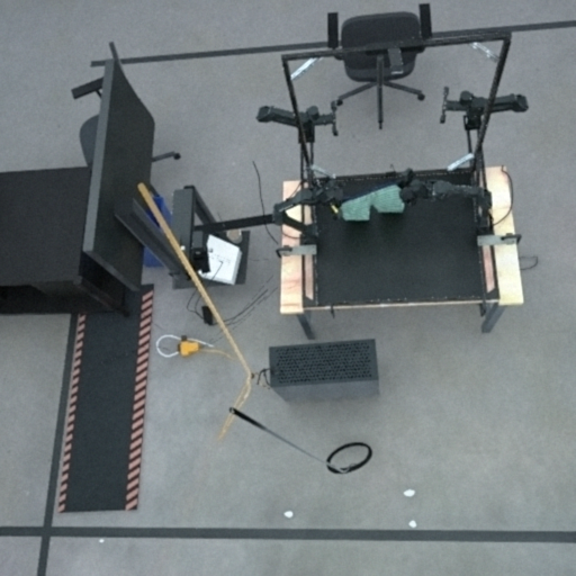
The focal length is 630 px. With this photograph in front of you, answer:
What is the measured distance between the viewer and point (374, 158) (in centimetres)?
446.0

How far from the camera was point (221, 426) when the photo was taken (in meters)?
4.024

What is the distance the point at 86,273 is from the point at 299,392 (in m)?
1.616

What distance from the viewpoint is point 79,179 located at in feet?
12.740

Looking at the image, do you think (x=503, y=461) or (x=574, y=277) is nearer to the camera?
(x=503, y=461)

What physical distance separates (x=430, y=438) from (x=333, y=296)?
1181 mm

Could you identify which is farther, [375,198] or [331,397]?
[331,397]

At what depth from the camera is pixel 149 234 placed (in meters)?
2.853

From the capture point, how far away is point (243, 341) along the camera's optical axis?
13.712 ft

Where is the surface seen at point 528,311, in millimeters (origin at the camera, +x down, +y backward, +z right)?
(146, -3969, 1518)

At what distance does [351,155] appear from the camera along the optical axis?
4492mm

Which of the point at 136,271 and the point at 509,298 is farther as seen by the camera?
the point at 509,298

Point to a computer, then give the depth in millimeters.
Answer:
(318, 361), 3486 millimeters

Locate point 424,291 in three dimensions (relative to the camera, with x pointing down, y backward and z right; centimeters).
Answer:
(2.0, -325.2, 70.8)

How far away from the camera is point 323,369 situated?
11.380 ft

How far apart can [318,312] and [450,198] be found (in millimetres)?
1211

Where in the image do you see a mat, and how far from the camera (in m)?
[131, 332], 4.307 m

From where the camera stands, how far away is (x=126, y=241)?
2.806 metres

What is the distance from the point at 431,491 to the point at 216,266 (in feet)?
6.221
